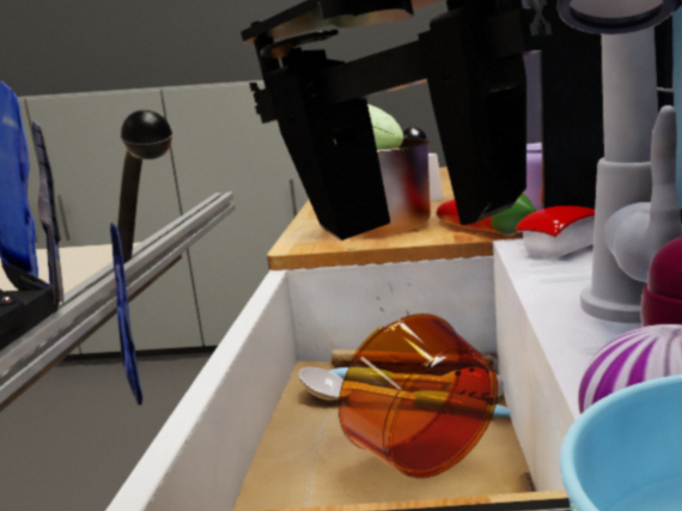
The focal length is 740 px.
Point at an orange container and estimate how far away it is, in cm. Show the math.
Location: (424, 421)
Opposite edges: (367, 449), (467, 342)
Size in the image = √((467 - 367)² + (449 - 342)²) = 146 px
Real size ≈ 7.6 cm
Distance = focal length · real size / size in the image = 740 · 7.6 / 146 = 38.5 cm
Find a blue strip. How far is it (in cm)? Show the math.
Location: (7, 200)
Opposite edges: (11, 90), (35, 290)
Size in the image = √((35 - 11)² + (290 - 90)²) = 201 px
Real size ≈ 10.9 cm
Distance = focal length · real size / size in the image = 740 · 10.9 / 201 = 40.1 cm
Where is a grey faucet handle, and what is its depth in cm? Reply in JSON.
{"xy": [627, 244], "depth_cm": 33.0}
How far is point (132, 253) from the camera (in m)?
0.545
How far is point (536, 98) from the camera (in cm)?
82.1
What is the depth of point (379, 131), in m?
0.559
